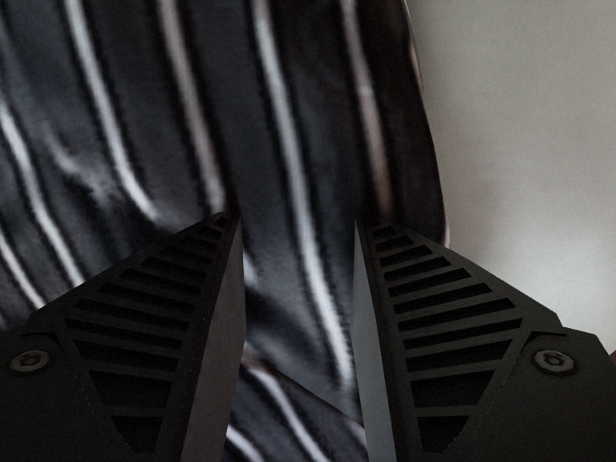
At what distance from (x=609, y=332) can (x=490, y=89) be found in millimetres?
97

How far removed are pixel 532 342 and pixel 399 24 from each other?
0.207ft

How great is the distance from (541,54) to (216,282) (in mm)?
100

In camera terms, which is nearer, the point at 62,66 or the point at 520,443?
the point at 520,443

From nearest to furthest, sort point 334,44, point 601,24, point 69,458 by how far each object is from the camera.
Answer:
point 69,458, point 334,44, point 601,24

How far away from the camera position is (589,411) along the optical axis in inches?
2.87

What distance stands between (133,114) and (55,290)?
0.173 ft

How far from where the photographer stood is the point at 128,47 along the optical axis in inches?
4.42

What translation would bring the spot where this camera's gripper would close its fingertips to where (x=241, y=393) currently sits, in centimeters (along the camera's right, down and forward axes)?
(-1.4, 2.9, 2.4)

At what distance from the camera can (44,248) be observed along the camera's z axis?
13.8 cm

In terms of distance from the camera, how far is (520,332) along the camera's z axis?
87 mm

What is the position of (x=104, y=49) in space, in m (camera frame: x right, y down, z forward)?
(-0.035, -0.032, 0.113)

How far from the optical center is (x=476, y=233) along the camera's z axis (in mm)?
189

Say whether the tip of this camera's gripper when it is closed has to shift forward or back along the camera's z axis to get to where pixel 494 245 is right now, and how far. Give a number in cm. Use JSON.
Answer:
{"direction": "forward", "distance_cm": 6.3}

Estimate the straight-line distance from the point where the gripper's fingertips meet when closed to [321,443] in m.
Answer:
0.056

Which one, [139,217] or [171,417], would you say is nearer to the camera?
[171,417]

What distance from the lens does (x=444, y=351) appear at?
0.083m

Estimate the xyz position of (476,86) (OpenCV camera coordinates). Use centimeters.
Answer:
(4.2, -3.6, 16.0)

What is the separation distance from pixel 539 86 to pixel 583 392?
10.1cm

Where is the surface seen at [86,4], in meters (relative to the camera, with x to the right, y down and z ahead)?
(-0.038, -0.038, 0.110)

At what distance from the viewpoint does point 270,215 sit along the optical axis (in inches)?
4.82

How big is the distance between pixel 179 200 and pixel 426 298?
0.175 feet

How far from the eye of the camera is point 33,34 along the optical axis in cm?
11.3

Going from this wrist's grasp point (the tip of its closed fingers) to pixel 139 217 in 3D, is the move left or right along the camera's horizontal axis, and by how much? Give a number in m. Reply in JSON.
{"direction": "left", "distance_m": 0.032}

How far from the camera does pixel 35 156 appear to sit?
12.6 cm

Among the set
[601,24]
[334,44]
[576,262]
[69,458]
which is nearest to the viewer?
[69,458]

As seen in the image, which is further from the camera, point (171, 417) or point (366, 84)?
point (366, 84)
